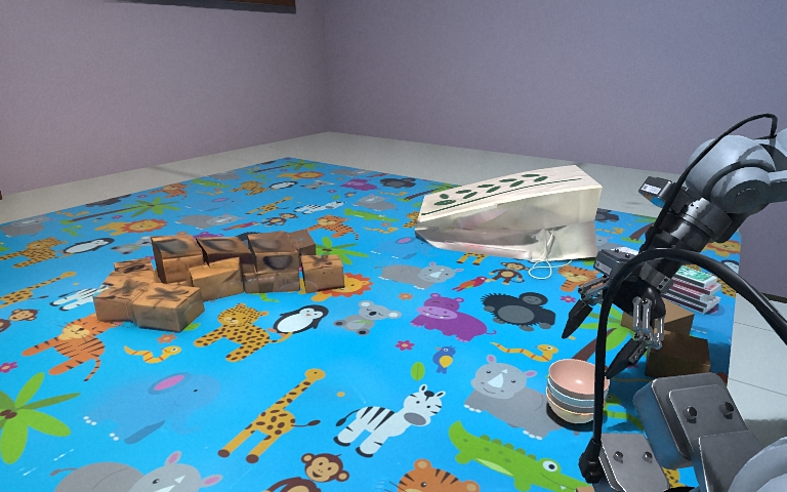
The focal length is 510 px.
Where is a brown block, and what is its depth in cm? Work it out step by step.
Position in the image: (164, 306)
Edge pixels: (132, 303), (203, 312)
Size in the image = sqrt((203 - 132)^2 + (312 - 303)^2) = 72 px
Physical size ≈ 12.6 cm
Distance from the camera = focal length * physical size / size in the image = 510 * 12.6 / 72 = 89.2 cm
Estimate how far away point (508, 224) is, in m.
1.33
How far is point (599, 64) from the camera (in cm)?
215.2
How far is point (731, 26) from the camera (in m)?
1.87
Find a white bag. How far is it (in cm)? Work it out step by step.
Position in the image: (502, 216)
Edge pixels: (429, 243), (595, 215)
Size in the image = sqrt((595 - 429)^2 + (243 - 215)^2) = 168 px
Physical size ≈ 41.6 cm
Distance from the camera = focal length * physical size / size in the image = 510 * 41.6 / 168 = 126.3 cm
